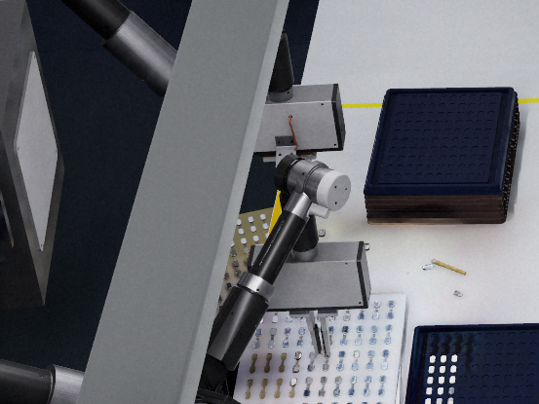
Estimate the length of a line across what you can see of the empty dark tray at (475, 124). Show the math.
Physical size ~ 20.5 cm
Opposite edges: (374, 141), (510, 141)
Apparent size = 510 - 374 = 136 px
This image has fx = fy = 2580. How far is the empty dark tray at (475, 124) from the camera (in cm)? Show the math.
Distance from the camera = focal length * physical size / apparent size = 2580 * 20.5 / 136 = 388.9 cm
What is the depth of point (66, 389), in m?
3.10
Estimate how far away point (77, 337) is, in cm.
487.0
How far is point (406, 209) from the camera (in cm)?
378.9
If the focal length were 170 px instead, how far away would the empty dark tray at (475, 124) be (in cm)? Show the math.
Distance from the camera = focal length * physical size / apparent size = 170 * 20.5 / 136 = 25.6 cm
